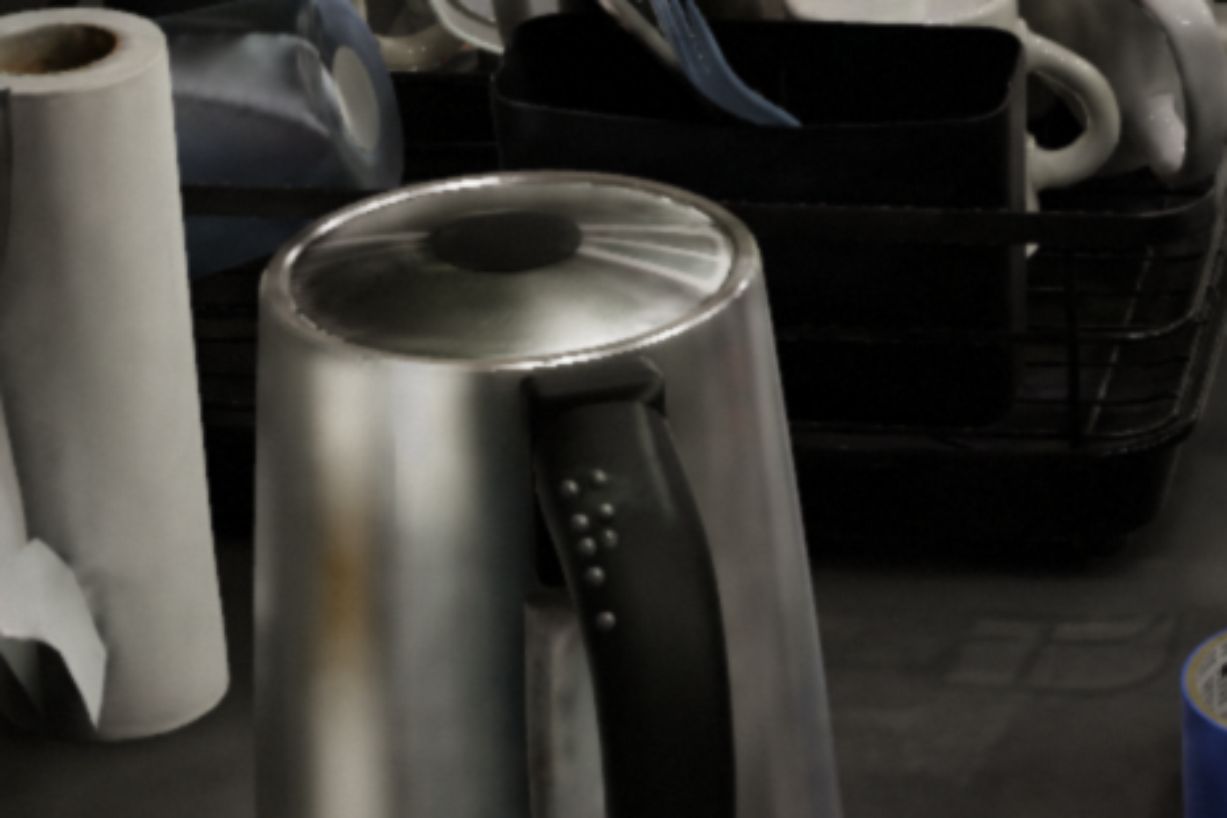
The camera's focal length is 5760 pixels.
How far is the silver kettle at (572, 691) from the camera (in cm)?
139.0
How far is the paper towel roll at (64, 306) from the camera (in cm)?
167.1
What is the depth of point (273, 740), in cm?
139.5
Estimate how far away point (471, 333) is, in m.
1.330
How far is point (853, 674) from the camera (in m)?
1.676
